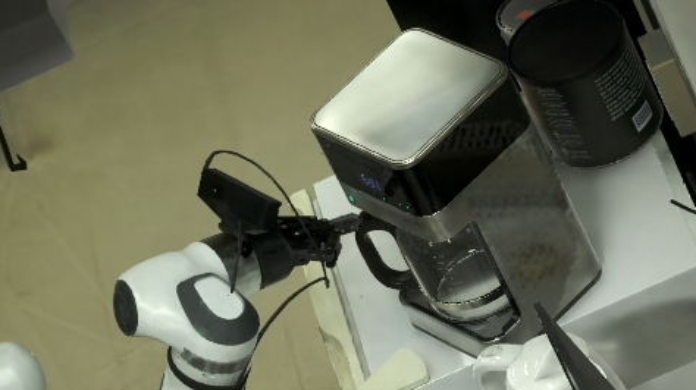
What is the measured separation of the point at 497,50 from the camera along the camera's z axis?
4772 mm

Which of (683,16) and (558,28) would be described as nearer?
(683,16)

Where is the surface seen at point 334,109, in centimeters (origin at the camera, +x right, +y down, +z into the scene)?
(-1.7, -10.6, 431.6)

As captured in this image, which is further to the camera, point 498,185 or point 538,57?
point 538,57

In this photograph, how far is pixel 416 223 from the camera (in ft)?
13.991

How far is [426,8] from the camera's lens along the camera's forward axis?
15.448 ft

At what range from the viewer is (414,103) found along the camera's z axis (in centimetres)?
426.2

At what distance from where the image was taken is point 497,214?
4.301m

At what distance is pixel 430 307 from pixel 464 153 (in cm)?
30.9

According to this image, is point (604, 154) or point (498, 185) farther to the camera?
point (604, 154)

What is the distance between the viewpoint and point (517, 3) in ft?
15.425

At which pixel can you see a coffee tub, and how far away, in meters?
(630, 104), 4.570 meters

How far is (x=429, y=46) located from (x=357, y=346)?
0.451 metres

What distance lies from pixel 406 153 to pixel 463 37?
0.581 metres

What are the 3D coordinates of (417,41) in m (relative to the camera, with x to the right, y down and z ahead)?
(0.087, -0.191, 4.350)

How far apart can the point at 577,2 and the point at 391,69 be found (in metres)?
0.393

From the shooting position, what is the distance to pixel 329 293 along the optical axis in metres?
4.644

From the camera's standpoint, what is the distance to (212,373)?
13.509 ft
